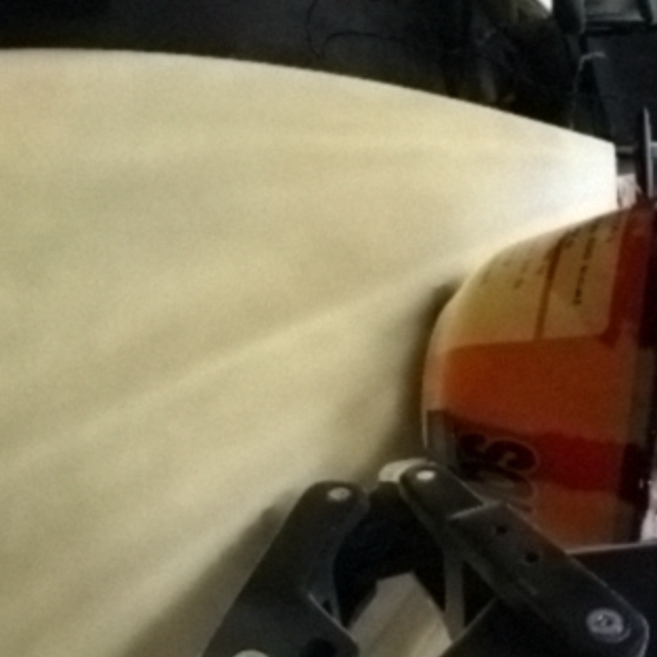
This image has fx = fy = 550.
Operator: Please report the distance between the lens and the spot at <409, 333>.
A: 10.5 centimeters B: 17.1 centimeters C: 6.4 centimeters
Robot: B
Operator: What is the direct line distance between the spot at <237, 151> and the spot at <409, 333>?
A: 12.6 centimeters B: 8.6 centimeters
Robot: B
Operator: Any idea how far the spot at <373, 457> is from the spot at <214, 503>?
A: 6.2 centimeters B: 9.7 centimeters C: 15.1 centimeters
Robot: A
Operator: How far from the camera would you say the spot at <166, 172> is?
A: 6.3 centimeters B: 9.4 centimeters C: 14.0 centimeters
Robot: B
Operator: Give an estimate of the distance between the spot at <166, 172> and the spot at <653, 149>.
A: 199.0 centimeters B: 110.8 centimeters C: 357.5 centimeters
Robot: A
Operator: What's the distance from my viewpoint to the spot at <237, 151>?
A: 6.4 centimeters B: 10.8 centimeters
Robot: B
